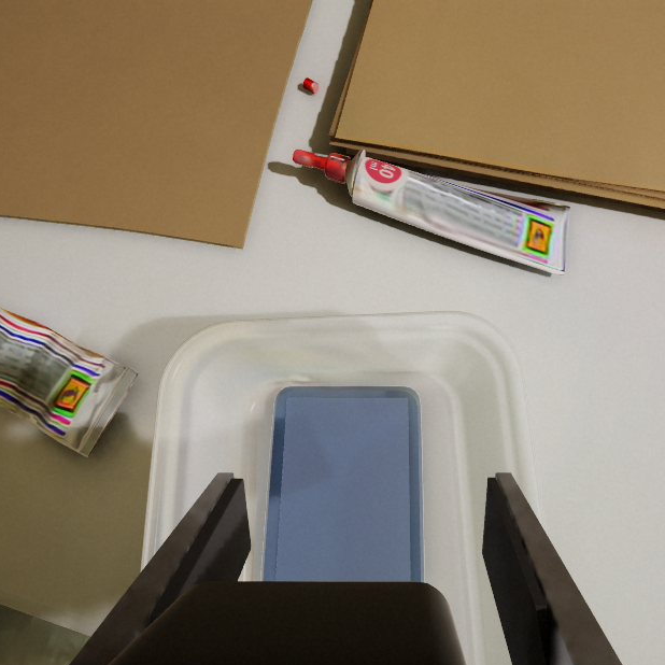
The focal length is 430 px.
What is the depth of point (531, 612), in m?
0.077
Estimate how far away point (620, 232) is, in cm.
22.0
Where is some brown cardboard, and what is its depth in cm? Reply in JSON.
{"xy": [450, 163], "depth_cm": 21.6}
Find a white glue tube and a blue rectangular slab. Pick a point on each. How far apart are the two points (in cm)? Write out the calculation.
White glue tube: at (34, 387), depth ≈ 19.4 cm
Blue rectangular slab: at (361, 440), depth ≈ 18.2 cm
Gap across the image ≈ 14.9 cm
Depth gap = 19.4 - 18.2 = 1.2 cm
Straight-line distance = sqrt(gap across the image^2 + depth gap^2) = sqrt(14.9^2 + 1.2^2) = 14.9 cm
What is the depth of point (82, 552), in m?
0.178
